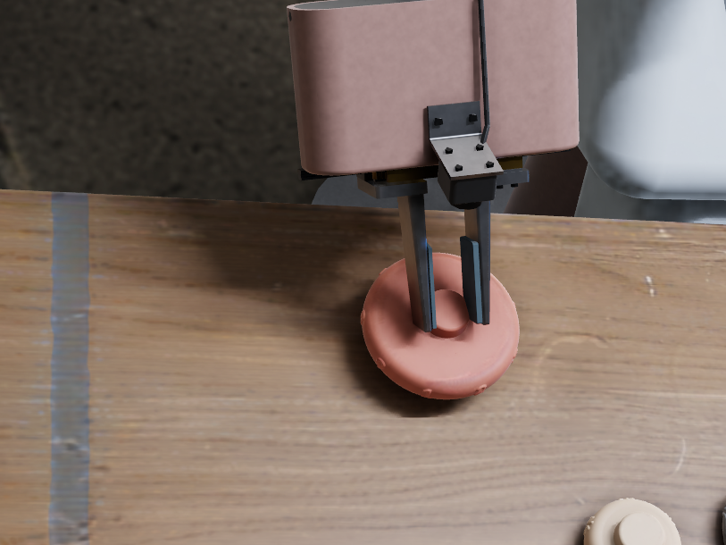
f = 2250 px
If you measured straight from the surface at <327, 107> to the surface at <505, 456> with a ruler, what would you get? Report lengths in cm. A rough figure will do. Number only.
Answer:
21
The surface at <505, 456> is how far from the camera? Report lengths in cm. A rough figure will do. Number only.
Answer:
118
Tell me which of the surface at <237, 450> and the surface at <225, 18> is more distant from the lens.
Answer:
surface at <225, 18>
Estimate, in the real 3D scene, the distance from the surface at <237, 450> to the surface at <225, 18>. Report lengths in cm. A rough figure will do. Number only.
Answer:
125
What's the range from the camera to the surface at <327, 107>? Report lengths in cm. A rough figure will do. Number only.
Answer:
110
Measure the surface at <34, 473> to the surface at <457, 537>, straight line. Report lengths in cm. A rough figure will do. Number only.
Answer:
22
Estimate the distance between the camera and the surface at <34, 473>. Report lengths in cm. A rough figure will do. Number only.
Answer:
112
